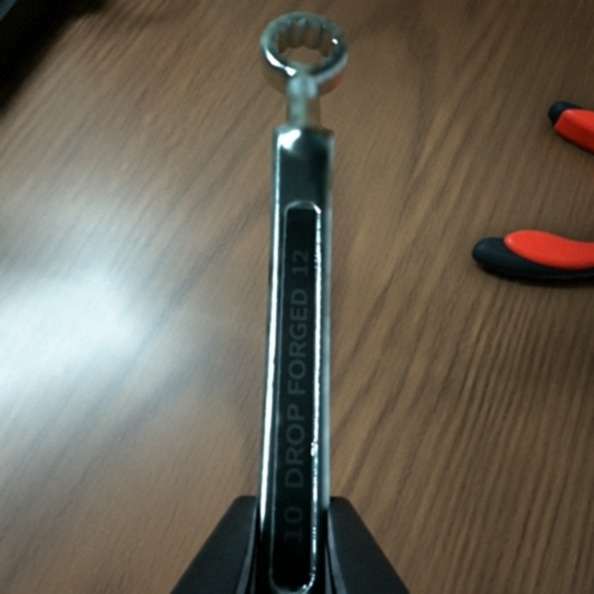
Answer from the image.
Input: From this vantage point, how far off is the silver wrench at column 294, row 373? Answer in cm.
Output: 9.0 centimeters
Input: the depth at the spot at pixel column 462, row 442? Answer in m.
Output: 0.222 meters
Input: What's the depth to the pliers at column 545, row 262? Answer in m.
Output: 0.236 meters
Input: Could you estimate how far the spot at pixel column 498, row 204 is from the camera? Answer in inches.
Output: 10.3 inches
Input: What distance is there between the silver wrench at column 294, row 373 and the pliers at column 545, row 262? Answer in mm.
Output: 179 millimeters
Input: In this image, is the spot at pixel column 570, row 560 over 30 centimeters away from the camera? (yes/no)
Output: No
